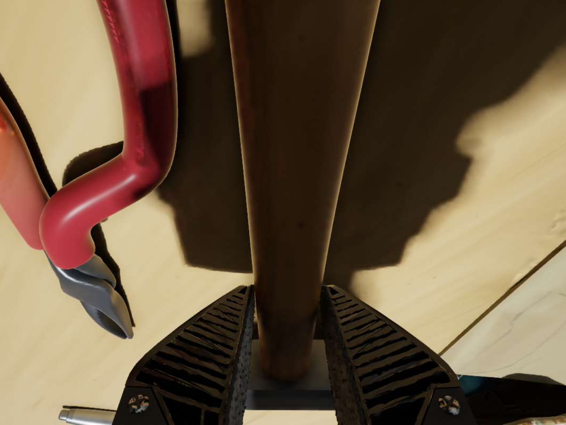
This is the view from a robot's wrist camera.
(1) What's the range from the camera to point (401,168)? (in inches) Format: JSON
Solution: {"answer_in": 4.6}
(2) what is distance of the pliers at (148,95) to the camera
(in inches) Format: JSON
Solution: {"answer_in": 3.3}
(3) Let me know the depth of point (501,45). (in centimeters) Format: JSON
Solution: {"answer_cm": 9.1}
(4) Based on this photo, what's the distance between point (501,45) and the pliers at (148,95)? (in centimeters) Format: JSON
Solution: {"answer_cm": 8.2}
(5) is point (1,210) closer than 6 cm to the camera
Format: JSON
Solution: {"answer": false}
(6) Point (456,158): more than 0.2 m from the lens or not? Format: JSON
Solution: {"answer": false}
